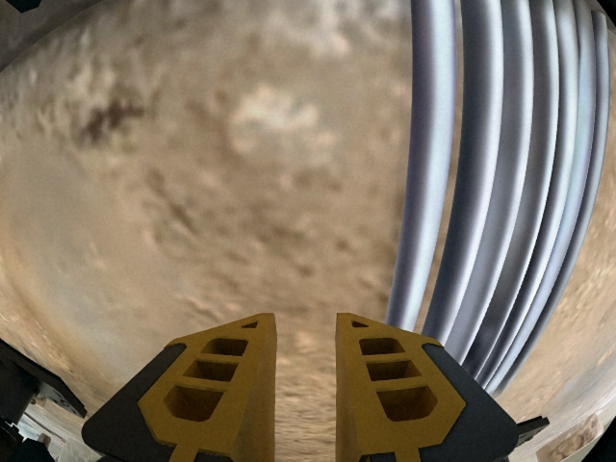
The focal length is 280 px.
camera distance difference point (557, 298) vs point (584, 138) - 30 millimetres
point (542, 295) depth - 84 millimetres
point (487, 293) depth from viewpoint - 82 millimetres
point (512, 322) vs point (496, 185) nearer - point (496, 185)
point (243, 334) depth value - 71 millimetres
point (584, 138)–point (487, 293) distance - 64 millimetres
